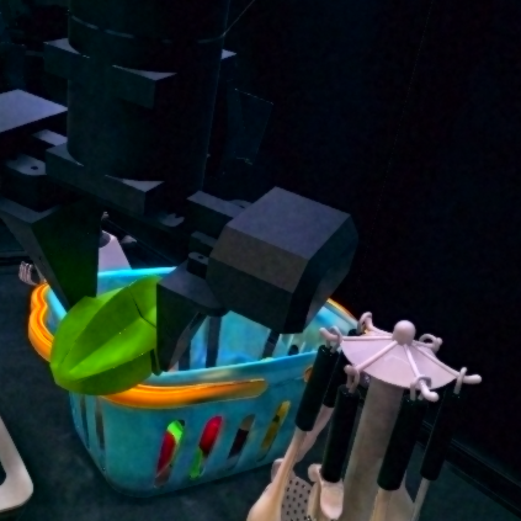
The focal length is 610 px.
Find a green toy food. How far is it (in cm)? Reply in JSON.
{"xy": [116, 331], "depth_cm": 28.0}
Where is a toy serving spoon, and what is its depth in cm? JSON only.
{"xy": [320, 373], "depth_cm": 33.5}
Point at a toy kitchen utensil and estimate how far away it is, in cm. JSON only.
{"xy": [434, 451], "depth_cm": 32.1}
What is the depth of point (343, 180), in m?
0.67
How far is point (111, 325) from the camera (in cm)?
27.9
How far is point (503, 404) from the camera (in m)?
0.55
